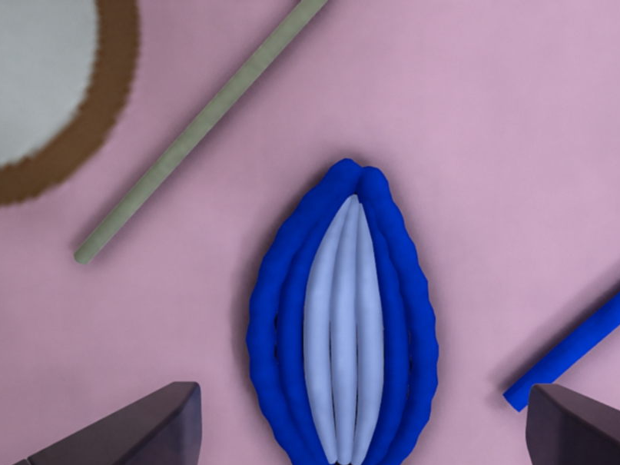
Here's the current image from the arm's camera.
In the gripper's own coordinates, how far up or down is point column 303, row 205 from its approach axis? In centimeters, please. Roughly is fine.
up by 3 cm
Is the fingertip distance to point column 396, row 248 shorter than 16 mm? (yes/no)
no
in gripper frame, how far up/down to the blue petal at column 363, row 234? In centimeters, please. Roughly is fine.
up by 2 cm
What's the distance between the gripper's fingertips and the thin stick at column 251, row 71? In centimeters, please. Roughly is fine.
roughly 7 cm
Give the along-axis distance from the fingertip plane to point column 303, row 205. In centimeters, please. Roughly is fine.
roughly 3 cm
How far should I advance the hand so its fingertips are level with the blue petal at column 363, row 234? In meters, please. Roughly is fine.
roughly 0.03 m
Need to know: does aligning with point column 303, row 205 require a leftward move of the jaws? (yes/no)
yes
